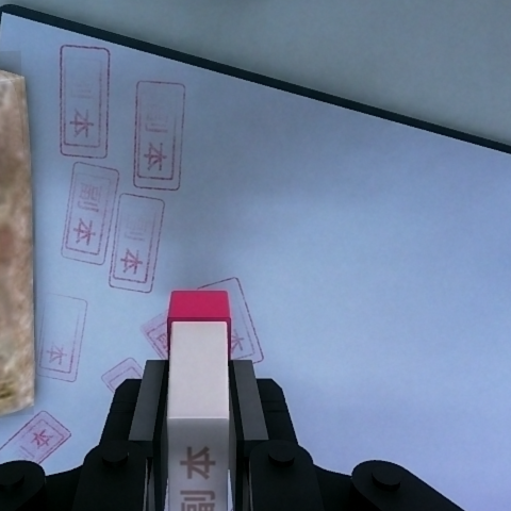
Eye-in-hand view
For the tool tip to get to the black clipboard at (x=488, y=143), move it 10.5 cm to the right, 6.0 cm up and 7.4 cm forward.
